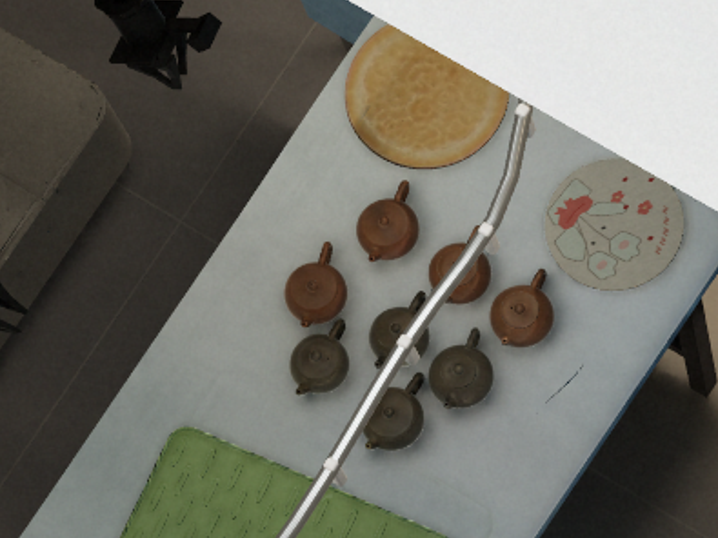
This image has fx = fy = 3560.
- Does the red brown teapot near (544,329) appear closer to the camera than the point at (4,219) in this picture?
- Yes.
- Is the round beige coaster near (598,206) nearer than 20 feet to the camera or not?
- Yes.
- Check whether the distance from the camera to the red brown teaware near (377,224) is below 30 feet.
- Yes.
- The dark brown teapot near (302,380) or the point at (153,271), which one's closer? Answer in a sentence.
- The nearer to the camera, of the point at (153,271) and the dark brown teapot near (302,380), is the dark brown teapot near (302,380).
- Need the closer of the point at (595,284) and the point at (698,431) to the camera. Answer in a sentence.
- In this photo, of the point at (595,284) and the point at (698,431), the one closer to the camera is the point at (595,284).
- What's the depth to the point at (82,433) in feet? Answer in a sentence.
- From the look of it, the point at (82,433) is 17.5 feet from the camera.
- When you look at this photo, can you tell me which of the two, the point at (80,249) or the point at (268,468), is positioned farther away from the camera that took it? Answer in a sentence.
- Of the pair the point at (80,249) and the point at (268,468), the one farther out is the point at (80,249).
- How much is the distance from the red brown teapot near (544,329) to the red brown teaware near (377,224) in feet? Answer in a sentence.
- In the real scene, the red brown teapot near (544,329) and the red brown teaware near (377,224) are separated by 0.8 feet, point to point.
